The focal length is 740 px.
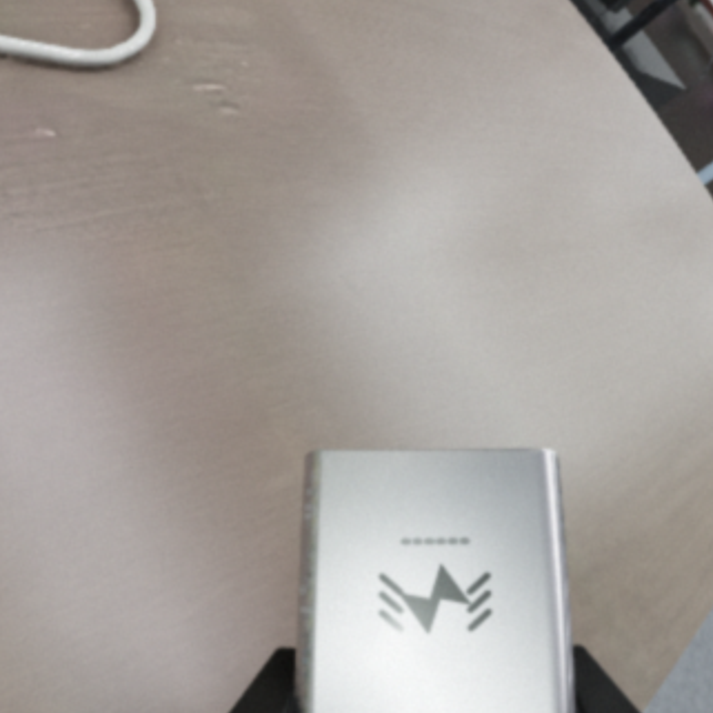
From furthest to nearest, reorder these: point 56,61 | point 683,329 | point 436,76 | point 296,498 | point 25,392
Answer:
point 683,329, point 436,76, point 56,61, point 296,498, point 25,392

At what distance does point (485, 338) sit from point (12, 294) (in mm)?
208

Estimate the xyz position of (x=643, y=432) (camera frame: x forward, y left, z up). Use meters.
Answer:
(0.388, -0.158, -0.040)

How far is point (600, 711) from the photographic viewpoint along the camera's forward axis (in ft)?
0.309

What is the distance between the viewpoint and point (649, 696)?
29.0 cm

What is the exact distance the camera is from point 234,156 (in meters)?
0.295

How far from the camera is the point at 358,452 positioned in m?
0.119

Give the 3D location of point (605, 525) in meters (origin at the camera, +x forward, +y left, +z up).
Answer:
(0.327, -0.116, -0.078)

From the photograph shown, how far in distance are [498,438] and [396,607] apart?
0.211 meters

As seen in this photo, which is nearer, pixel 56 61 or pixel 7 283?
pixel 7 283

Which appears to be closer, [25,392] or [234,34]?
[25,392]

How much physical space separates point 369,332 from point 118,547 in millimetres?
137

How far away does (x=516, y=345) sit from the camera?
0.350 metres

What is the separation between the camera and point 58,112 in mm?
250

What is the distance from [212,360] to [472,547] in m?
0.149

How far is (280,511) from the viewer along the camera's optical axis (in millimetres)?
229

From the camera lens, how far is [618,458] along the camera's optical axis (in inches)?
14.16

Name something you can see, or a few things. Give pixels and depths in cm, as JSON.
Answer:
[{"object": "silver charger adapter", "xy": [460, 631], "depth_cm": 10.3}]
